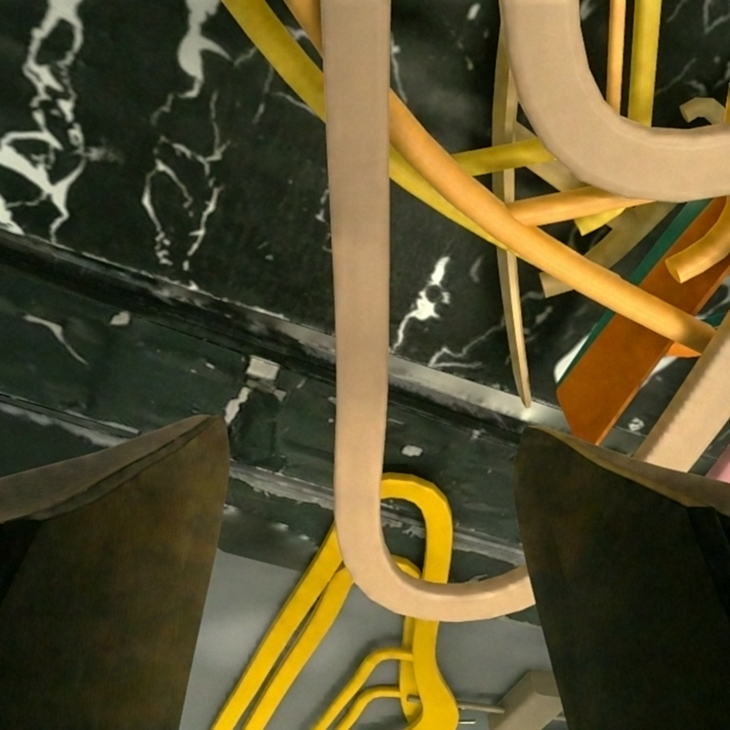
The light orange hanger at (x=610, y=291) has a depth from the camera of 6.2 inches.
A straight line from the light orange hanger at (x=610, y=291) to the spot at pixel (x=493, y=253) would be 2.8 inches long.
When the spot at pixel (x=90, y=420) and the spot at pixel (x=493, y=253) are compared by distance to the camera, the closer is the spot at pixel (x=493, y=253).
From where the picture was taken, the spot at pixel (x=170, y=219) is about 8.4 inches away.
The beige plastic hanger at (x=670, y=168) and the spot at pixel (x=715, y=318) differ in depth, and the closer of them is the beige plastic hanger at (x=670, y=168).
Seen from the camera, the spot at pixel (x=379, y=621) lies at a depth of 14.6 inches.
